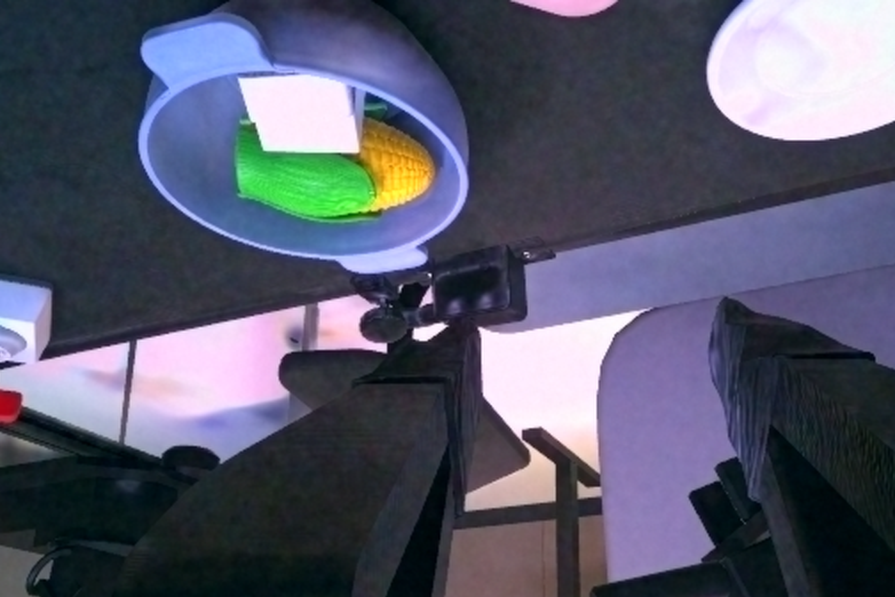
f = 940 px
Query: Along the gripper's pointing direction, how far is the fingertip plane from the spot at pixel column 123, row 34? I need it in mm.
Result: approx. 249 millimeters
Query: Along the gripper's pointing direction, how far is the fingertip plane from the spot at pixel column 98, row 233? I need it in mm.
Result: approx. 318 millimeters
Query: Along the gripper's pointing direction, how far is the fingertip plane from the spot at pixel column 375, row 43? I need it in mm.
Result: approx. 199 millimeters
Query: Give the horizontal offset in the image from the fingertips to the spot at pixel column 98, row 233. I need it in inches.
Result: left by 9.0 inches
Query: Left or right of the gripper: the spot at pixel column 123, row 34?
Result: left
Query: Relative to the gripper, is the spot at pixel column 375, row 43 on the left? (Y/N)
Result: Y
